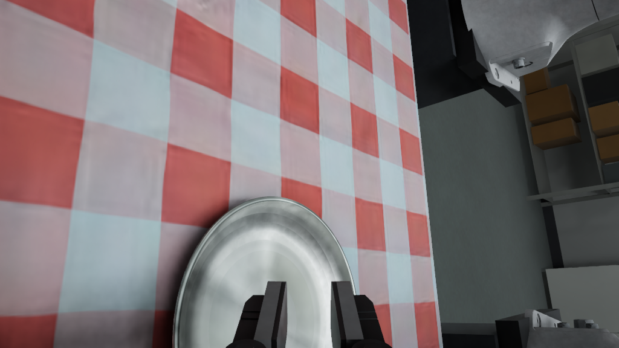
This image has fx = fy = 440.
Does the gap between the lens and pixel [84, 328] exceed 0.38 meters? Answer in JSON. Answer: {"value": false}
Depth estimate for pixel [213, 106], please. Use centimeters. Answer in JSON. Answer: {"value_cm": 24.9}
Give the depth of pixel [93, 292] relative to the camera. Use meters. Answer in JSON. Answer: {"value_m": 0.180}
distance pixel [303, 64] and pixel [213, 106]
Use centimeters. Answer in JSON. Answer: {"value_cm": 10.0}
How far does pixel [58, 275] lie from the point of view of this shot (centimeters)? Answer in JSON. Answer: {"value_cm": 17.2}
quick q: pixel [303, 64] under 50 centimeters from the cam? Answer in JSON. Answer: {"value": true}
